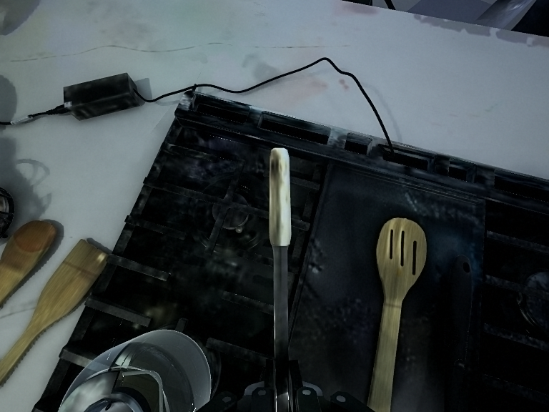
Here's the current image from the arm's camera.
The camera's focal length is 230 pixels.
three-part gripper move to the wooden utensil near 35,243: Left 0.357 m, up 0.093 m and forward 0.154 m
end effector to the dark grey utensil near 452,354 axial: 0.092 m
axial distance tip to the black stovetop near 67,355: 0.108 m
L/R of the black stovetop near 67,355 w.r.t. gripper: Left
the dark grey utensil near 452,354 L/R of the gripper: Right
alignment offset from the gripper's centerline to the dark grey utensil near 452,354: Right 0.197 m and down 0.030 m
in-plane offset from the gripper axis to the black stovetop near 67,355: Left 0.254 m and down 0.039 m
